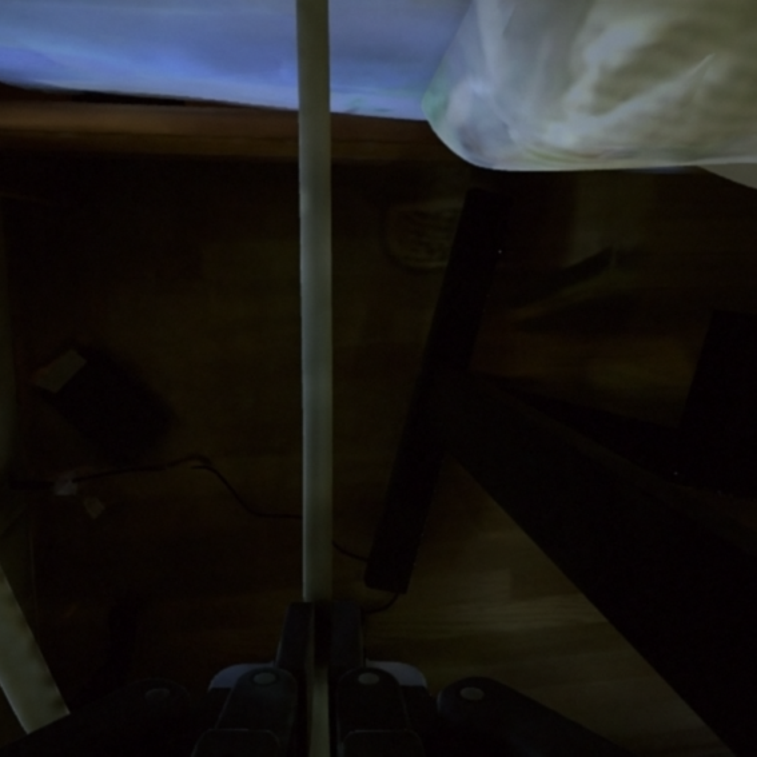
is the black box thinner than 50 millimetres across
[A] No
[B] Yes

A

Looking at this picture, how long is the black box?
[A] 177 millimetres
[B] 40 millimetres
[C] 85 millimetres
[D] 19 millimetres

A

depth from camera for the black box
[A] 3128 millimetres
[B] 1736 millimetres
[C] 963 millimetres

C

